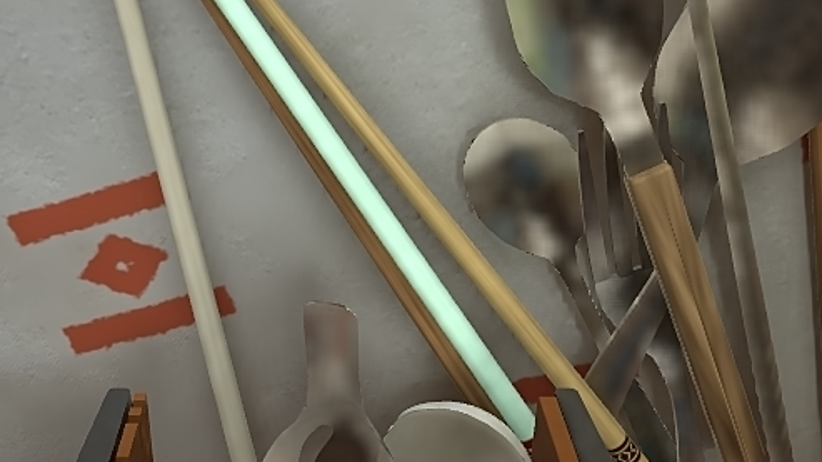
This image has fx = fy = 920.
(1) Determine the lateral and vertical displacement of the end effector required to align it with the tan decorated chopstick near (369, 132) in the tool frame. Use millimetres. Answer in JSON. Use signs: + is right and up.
Solution: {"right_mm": 6, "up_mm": 37}
(2) whats the distance to the steel chopstick near (742, 249) from the gripper fingers
Use millimetres. Answer in JSON.
Solution: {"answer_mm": 99}
(3) Would the steel spoon near (561, 25) remain out ahead of the end effector after it moves 30 millimetres forward? Answer in JSON.
Solution: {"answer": true}
(4) The small steel teaspoon near (539, 202), relative to the gripper: left side or right side? Answer in JSON.
Solution: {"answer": "right"}
(5) Need the vertical delta between the gripper's pointing axis and the small steel teaspoon near (539, 202) in gripper coordinates. Use millimetres. Answer in JSON. Use signs: + is up.
Solution: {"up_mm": 17}
